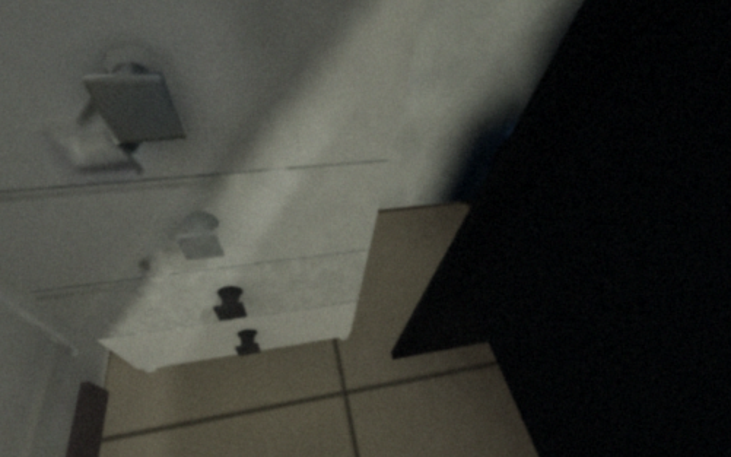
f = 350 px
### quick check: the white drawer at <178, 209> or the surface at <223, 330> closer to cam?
The white drawer at <178, 209>.

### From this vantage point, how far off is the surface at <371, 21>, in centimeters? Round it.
24cm.

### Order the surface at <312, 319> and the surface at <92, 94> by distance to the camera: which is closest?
The surface at <92, 94>.

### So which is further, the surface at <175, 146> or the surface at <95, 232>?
The surface at <95, 232>.

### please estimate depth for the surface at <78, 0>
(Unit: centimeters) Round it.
19cm.

